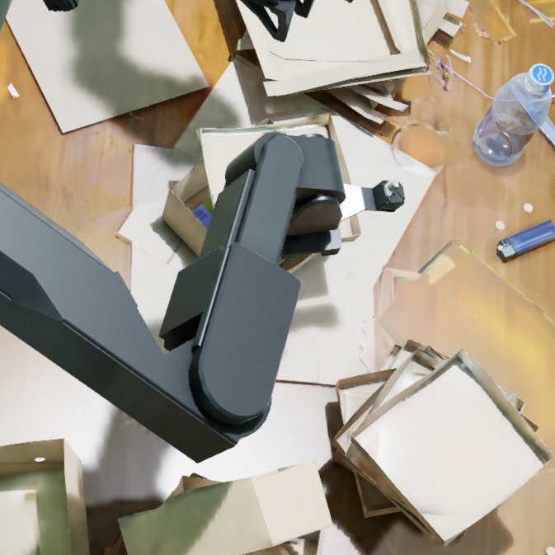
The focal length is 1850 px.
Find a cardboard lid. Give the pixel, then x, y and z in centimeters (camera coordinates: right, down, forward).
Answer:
[458, 420], at (19.2, 15.2, 196.1)

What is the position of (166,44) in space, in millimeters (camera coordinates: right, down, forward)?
(-132, -279, 2218)

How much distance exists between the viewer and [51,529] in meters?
1.870

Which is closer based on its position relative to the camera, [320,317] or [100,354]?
[100,354]

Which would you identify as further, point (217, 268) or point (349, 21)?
point (349, 21)

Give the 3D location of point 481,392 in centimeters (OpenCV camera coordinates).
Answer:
(21.8, 12.3, 197.3)

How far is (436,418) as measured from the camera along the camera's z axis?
1.961 m

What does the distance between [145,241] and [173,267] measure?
0.145ft

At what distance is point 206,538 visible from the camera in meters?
1.740

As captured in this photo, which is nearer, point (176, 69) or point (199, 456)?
point (199, 456)

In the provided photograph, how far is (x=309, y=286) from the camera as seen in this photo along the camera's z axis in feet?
6.951

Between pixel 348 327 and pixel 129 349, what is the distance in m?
0.549

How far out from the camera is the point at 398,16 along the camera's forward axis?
87.33 inches

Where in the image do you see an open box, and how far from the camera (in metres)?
[5,513], 1.887 metres

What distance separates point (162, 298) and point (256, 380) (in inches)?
17.80

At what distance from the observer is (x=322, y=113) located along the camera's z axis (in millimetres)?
2224

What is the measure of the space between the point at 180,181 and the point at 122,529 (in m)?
0.456

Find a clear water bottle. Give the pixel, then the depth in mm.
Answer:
(495, 133), 2191 mm

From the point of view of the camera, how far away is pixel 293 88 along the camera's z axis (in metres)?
2.158

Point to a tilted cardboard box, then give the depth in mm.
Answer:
(217, 533), 1735 mm

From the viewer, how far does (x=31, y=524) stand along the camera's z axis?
6.157ft
